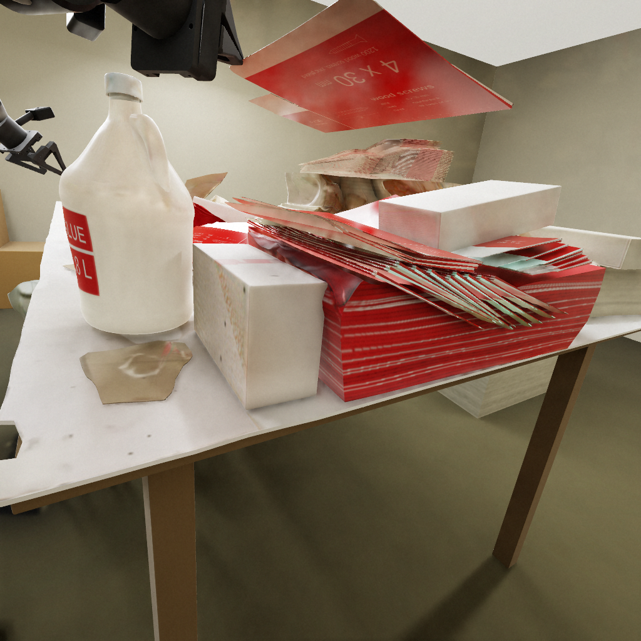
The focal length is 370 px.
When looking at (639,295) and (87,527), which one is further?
(87,527)

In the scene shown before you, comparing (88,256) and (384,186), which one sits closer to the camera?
(88,256)

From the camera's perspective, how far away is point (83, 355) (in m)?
0.43

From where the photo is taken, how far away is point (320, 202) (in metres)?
1.00

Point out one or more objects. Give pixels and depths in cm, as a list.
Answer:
- white block [429,220]: 45.6 cm
- flat red carton [504,246]: 45.4 cm
- cardboard scrap [151,363]: 42.6 cm
- white plastic jug [114,248]: 44.1 cm

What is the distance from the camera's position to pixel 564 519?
4.732 ft

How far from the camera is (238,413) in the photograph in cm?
35.3

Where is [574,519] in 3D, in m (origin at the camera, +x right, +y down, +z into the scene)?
(0.980, 0.770, 1.444)

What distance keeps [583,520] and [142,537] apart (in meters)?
1.61

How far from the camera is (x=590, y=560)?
50.40 inches

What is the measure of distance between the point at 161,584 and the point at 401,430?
1557 mm

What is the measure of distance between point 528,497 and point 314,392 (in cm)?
108.6

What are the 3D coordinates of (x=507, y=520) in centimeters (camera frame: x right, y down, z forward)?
(60.2, 64.4, 120.5)

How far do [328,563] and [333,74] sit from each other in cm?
129.5

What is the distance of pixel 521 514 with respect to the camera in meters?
1.16

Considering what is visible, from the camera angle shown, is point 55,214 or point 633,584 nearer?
point 633,584

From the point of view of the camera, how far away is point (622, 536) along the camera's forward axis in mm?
1389

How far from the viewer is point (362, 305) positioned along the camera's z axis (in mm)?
336
